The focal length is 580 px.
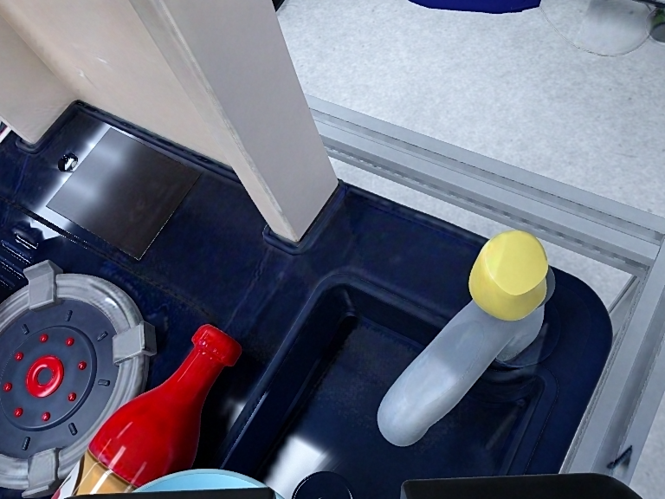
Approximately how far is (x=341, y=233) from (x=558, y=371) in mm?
91

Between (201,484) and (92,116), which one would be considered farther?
(92,116)

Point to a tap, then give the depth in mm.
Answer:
(502,332), 161 mm

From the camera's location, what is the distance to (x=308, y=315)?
0.209 m

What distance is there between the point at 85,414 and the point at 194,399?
0.166 ft

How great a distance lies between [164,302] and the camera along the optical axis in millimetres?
223

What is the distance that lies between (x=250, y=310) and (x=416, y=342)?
65 mm

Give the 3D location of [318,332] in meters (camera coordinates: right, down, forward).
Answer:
(-0.005, 0.031, 0.220)

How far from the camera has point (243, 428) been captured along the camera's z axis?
0.645 feet

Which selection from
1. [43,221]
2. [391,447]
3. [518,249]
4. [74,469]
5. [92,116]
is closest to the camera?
[518,249]

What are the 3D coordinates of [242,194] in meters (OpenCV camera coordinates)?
(-0.038, -0.023, 0.240)

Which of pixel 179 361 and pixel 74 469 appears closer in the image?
pixel 74 469

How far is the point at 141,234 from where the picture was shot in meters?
0.241

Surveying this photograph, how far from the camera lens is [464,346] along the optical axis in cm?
15.7

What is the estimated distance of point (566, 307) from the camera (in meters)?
0.196

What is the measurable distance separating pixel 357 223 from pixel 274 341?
2.16 inches

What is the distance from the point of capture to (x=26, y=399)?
0.699 feet

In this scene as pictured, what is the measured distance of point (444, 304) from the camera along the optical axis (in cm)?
20.4
